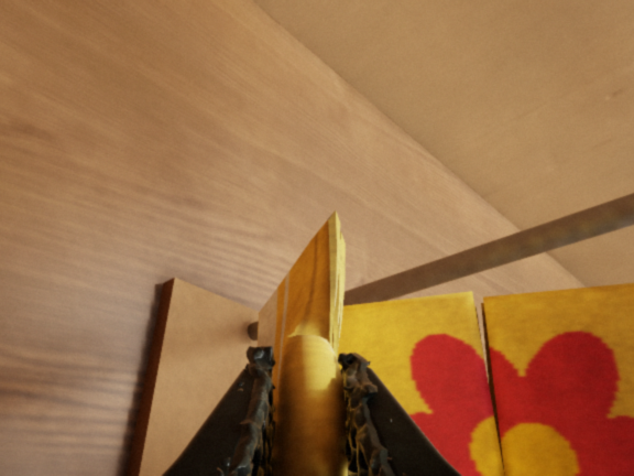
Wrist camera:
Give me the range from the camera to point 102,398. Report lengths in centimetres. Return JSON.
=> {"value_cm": 25.1}
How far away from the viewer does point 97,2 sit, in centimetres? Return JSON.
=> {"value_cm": 33.6}
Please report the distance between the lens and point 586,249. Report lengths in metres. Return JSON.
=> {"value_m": 1.026}
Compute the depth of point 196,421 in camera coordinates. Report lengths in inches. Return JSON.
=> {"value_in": 10.8}
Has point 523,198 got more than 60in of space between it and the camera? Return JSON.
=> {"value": false}
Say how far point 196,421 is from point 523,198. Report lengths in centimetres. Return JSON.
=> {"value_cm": 72.0}
